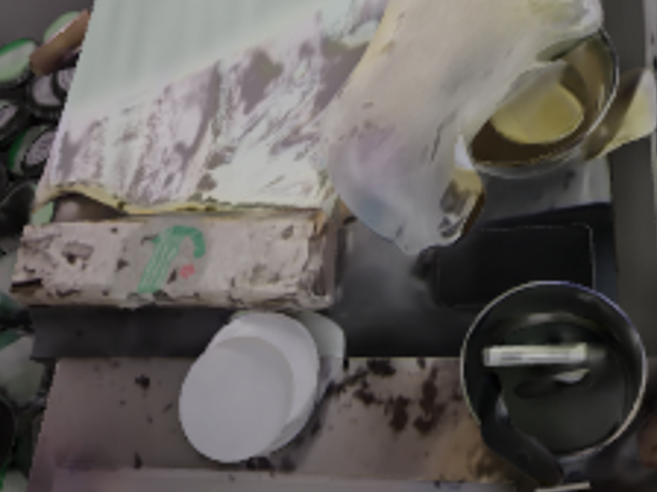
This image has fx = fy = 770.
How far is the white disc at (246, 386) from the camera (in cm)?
80.6
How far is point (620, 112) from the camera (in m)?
0.855
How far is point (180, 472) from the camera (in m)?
0.841
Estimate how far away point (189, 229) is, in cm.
90.5
